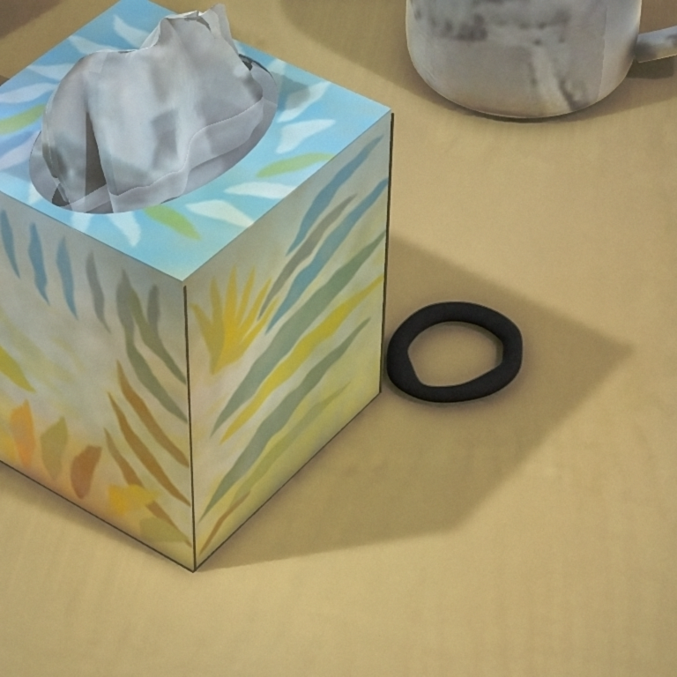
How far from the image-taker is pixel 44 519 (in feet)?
2.72

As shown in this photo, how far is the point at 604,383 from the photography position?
881 millimetres

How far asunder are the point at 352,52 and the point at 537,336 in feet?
0.64

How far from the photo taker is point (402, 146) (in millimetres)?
987

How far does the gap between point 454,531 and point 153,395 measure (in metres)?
0.12

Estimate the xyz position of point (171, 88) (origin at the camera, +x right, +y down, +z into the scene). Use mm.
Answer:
(-52, -78, 753)

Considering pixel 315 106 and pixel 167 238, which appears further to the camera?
pixel 315 106

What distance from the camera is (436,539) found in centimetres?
82.2

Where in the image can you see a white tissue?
[97,127]

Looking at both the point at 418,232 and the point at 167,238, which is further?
the point at 418,232

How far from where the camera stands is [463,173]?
97.4 centimetres

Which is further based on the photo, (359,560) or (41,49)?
(41,49)

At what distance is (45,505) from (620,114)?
31.6 centimetres

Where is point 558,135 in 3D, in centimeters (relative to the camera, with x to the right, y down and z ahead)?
(9.1, -8.4, 99.3)

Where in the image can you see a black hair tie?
[435,315]

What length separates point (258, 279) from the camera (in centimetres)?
76.5

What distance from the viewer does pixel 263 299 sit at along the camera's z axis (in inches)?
30.42

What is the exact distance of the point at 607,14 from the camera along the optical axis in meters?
0.97

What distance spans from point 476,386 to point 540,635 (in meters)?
0.11
